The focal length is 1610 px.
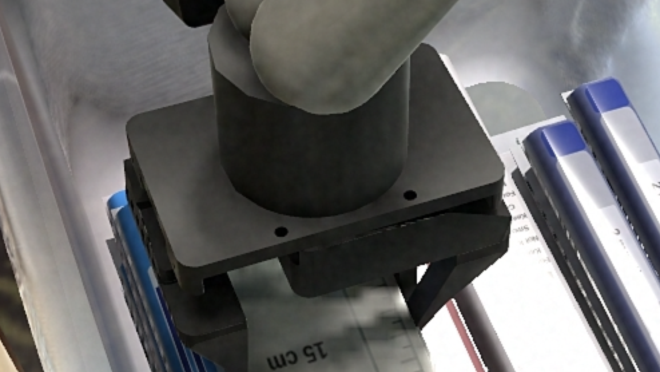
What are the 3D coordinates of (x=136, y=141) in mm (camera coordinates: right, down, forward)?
(-58, -13, 492)

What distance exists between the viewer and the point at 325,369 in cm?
54.3

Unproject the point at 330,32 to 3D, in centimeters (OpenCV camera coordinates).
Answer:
(0.0, -3.9, 41.6)

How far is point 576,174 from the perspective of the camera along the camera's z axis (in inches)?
24.19

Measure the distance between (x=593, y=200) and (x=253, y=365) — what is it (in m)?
0.152

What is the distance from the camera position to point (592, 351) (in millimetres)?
572

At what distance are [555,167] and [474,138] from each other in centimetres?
13.5

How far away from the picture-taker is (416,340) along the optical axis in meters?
0.550

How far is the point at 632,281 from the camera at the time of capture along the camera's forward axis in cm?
58.9

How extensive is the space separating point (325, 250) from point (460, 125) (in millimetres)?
60

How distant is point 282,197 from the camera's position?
0.465 meters

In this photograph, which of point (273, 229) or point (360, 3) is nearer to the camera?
point (360, 3)

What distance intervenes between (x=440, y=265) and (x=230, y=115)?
0.317 ft

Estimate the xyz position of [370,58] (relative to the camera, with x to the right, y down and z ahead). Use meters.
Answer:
(0.011, -0.033, 0.419)

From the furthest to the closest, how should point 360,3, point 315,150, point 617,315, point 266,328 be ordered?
point 617,315 > point 266,328 > point 315,150 > point 360,3

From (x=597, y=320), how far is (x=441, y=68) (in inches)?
6.00

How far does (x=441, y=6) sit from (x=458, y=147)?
88 mm

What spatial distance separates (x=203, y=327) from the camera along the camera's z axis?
0.480 meters

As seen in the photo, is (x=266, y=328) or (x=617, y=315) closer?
(x=266, y=328)

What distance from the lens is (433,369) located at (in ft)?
1.786

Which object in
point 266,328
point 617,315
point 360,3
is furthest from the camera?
point 617,315

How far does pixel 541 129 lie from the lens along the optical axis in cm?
62.7
